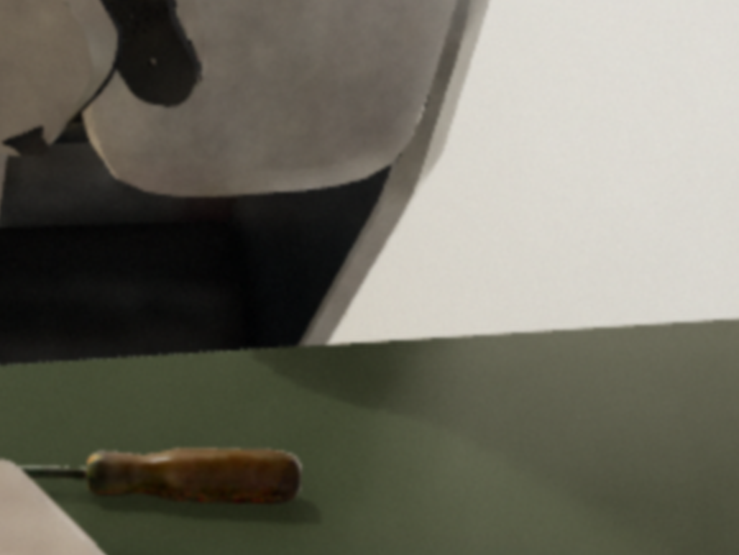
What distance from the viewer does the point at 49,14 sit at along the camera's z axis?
38.9 cm

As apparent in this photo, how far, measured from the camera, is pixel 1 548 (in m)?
0.493

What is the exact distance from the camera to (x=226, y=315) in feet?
3.738

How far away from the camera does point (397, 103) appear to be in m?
0.812

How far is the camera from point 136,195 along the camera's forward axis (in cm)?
112.7

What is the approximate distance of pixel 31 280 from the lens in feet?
3.642

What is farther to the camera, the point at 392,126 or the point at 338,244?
the point at 338,244

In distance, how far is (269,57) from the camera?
772 mm

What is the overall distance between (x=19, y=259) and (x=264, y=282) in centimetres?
13.9

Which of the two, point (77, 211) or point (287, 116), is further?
point (77, 211)

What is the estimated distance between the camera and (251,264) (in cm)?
113.7

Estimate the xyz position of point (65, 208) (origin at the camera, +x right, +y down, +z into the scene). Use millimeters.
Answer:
(-174, -39, 1124)

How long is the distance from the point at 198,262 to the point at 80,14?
758 mm

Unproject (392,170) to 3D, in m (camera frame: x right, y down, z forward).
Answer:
(0.011, -0.051, 0.918)

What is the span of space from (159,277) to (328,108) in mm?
359

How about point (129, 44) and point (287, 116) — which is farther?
point (287, 116)

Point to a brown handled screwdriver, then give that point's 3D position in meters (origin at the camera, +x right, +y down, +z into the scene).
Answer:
(218, 476), at (-0.049, 0.064, 0.629)

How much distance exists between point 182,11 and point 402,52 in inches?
13.96
